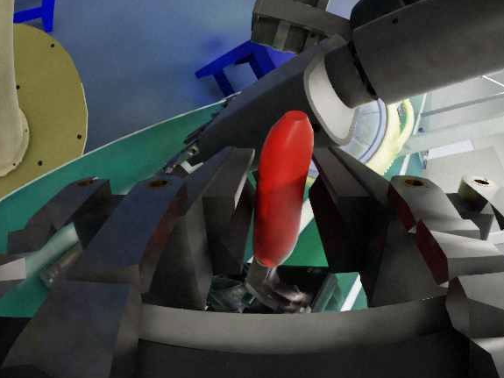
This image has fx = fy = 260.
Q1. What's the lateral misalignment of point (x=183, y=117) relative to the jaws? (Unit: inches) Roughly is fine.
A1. 6 inches left

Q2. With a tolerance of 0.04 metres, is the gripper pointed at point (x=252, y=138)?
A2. Yes

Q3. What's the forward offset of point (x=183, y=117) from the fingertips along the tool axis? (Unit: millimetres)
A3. 279 millimetres

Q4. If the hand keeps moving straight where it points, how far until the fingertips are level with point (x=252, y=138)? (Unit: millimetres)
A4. 32 millimetres

